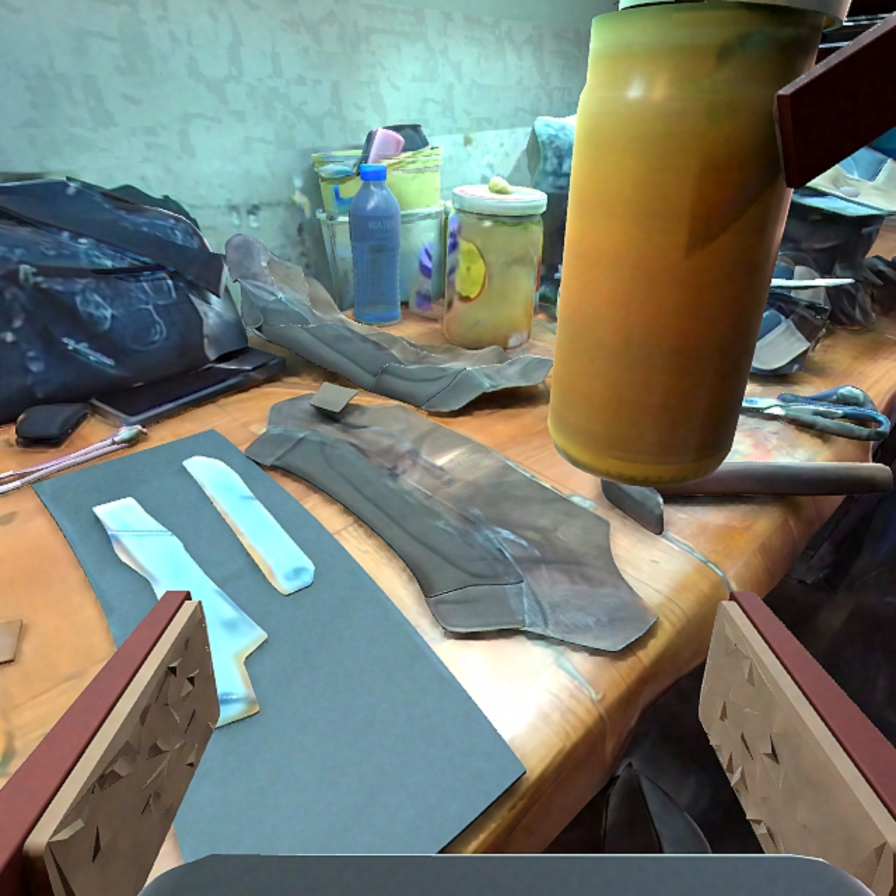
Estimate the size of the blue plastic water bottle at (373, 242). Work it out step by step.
Actual size ~ 16.5 cm
Opposite edges: (373, 180), (375, 324)
Apparent size = sqrt((375 - 373)**2 + (324 - 180)**2) = 144 px
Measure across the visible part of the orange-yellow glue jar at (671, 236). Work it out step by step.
Actual size ~ 6.0 cm
Opposite edges: (567, 212), (775, 261)
Apparent size = sqrt((775 - 567)**2 + (261 - 212)**2) = 214 px
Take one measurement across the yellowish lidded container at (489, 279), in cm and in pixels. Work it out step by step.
Actual size ~ 10.2 cm
Opposite edges: (445, 276), (535, 283)
Apparent size = sqrt((535 - 445)**2 + (283 - 276)**2) = 90 px
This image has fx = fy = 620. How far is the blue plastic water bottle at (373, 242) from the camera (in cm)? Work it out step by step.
Depth = focal length * actual size / apparent size = 620 * 16.5 / 144 = 71.0 cm
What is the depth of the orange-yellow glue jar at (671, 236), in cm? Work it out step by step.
Depth = focal length * actual size / apparent size = 620 * 6.0 / 214 = 17.4 cm
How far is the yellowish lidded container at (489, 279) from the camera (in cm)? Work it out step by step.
Depth = focal length * actual size / apparent size = 620 * 10.2 / 90 = 70.3 cm
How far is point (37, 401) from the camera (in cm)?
53.9
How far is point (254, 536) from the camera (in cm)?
40.8
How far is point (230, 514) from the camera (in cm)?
42.9
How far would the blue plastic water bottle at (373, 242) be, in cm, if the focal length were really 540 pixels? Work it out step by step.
Depth = focal length * actual size / apparent size = 540 * 16.5 / 144 = 61.9 cm
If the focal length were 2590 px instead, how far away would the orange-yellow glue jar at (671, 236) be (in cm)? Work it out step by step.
Depth = focal length * actual size / apparent size = 2590 * 6.0 / 214 = 72.6 cm
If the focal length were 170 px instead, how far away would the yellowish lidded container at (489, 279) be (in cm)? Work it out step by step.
Depth = focal length * actual size / apparent size = 170 * 10.2 / 90 = 19.3 cm
